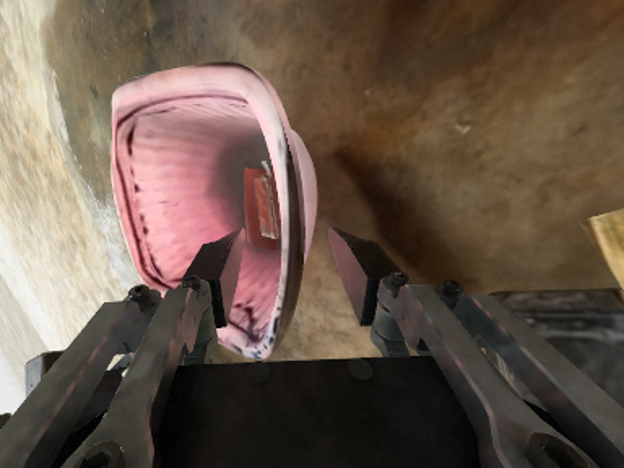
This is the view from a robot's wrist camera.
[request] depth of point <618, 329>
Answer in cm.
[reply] 16.6
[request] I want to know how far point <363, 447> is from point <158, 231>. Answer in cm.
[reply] 28.5
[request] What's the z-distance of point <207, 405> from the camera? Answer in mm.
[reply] 39
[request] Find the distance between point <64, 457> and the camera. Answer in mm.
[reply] 30
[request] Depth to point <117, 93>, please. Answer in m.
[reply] 0.180
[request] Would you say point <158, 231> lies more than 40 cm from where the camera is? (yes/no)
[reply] no
